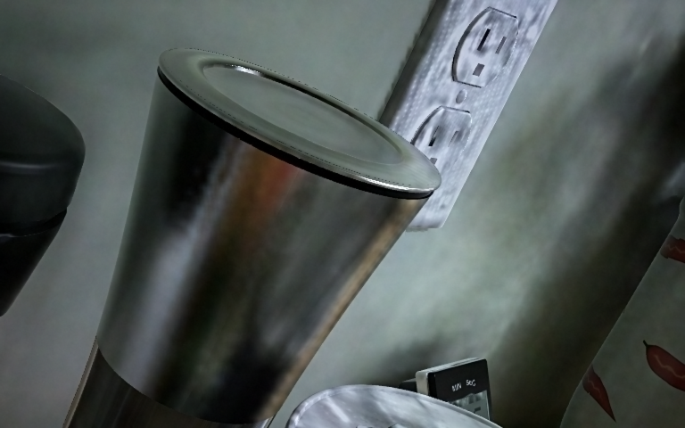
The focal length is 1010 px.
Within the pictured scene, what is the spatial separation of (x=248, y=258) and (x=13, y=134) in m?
0.051

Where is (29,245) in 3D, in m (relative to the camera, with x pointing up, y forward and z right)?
(-0.005, 0.172, -0.053)

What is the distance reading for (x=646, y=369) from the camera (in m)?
0.556

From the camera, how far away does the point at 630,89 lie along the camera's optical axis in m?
0.482

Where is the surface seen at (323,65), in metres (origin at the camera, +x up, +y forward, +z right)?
(0.047, 0.318, -0.006)

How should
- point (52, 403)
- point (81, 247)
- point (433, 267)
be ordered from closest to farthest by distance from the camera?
point (81, 247), point (52, 403), point (433, 267)

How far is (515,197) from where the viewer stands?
0.457 metres

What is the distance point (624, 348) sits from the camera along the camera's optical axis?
57.5 centimetres

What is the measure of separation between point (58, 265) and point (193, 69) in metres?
0.104

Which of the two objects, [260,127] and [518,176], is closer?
[260,127]

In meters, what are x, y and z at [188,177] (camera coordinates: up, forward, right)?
(0.007, 0.195, -0.030)

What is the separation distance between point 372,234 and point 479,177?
231 millimetres

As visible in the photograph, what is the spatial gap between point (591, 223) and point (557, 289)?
42 millimetres

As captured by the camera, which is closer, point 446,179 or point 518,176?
point 446,179

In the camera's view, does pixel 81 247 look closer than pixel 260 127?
No

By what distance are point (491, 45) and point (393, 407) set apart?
0.181 meters

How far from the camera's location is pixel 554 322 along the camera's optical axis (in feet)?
1.876

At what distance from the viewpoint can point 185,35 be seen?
27.2 centimetres

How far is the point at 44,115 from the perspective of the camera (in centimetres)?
18.4

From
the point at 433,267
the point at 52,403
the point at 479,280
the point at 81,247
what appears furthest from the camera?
the point at 479,280

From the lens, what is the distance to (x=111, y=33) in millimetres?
255

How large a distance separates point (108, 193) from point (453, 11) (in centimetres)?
13.5

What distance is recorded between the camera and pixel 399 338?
45.1 cm
